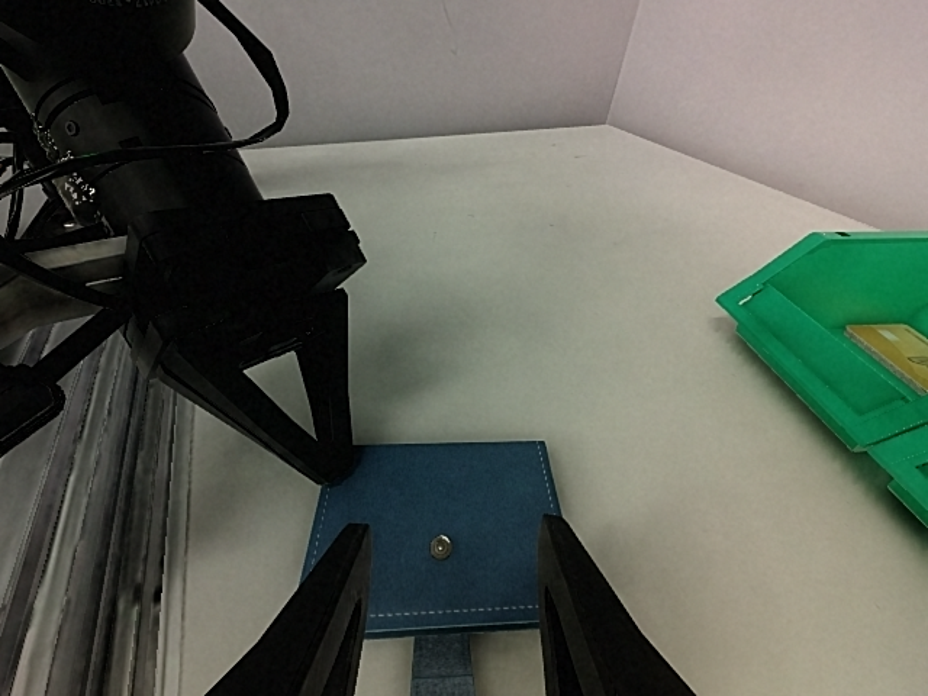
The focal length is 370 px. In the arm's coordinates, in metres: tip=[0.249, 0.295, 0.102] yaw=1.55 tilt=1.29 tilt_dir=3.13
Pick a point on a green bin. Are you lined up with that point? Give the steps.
Green bin: pixel (867, 402)
Spot straight below the gripper: (443, 600)
Offset right in the picture ≈ 0.213 m
Offset up in the picture ≈ 0.082 m
Picture right, in the arm's axes = (cos(yaw), sin(yaw)) = (cos(1.55), sin(1.55)) = (0.021, 1.000)
Picture up, in the arm's axes = (-sin(yaw), cos(yaw)) = (-1.000, 0.021)
Move = offset right * picture right + offset up * picture up = 0.213 * (0.021, 1.000) + 0.082 * (-1.000, 0.021) = (-0.078, 0.215) m
Target = tip + move = (0.249, 0.295) + (-0.078, 0.215) = (0.171, 0.510) m
Distance to move = sqrt((-0.078)^2 + 0.215^2) = 0.229 m
Lined up (within 0.02 m)? 0.229 >= 0.02, so no
